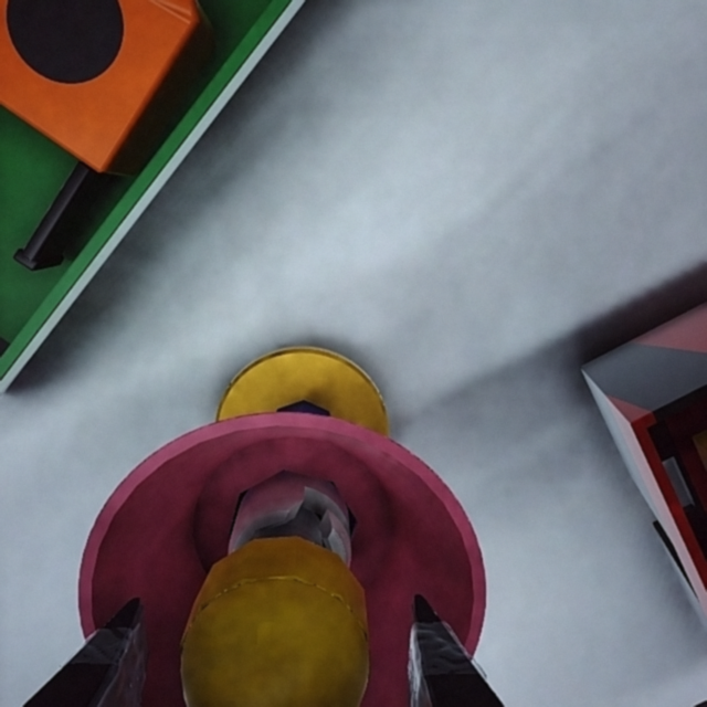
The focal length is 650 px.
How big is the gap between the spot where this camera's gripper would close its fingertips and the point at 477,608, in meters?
0.035

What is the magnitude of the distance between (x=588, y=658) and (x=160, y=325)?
181 millimetres

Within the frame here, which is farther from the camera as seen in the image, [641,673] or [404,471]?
[641,673]

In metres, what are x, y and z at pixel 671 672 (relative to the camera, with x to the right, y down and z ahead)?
(0.111, 0.111, 0.227)

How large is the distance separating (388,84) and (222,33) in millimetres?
46

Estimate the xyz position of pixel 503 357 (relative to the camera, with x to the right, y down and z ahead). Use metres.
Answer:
(0.046, 0.001, 0.200)

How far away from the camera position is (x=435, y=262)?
192 mm

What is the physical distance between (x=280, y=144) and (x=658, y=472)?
0.128 meters

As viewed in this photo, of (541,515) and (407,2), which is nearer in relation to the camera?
(407,2)

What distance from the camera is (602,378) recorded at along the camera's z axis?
0.175 m

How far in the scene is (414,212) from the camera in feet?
0.620

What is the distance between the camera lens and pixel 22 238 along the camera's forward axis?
0.599 ft

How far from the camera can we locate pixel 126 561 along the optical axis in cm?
11.7

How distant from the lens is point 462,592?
116mm

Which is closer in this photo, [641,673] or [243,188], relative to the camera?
[243,188]

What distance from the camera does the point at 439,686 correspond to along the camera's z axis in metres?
0.084

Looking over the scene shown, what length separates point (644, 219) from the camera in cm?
19.2

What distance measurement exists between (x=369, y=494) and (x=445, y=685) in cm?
5.5

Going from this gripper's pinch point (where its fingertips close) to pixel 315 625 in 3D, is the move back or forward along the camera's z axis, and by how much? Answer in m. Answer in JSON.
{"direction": "back", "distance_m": 0.017}

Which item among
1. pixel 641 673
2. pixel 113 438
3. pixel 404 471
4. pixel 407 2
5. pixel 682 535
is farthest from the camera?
pixel 641 673

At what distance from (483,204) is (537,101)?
3.2 centimetres

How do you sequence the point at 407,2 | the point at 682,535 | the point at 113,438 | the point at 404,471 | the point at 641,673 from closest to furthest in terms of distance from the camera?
the point at 404,471 < the point at 682,535 < the point at 407,2 < the point at 113,438 < the point at 641,673

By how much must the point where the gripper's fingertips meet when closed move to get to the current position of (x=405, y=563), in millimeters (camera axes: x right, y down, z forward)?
(23, 1, 27)

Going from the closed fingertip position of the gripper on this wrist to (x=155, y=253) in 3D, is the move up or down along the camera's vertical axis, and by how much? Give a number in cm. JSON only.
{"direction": "up", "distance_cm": 7.1}

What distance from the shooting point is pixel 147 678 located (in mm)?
119

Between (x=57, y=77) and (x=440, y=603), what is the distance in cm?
14.2

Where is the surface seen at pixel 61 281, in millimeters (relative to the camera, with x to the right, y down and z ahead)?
(-55, -14, 122)
